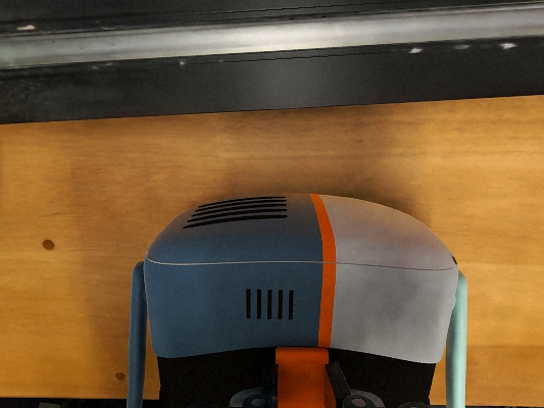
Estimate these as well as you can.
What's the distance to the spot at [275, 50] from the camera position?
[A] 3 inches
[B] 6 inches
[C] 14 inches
[B]
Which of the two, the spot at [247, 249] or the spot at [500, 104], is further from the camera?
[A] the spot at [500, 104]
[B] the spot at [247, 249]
[A]
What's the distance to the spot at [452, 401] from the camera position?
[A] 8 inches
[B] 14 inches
[A]
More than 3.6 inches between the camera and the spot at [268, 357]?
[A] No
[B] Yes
[B]
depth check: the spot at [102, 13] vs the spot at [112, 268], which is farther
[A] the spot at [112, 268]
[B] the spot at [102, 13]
[A]
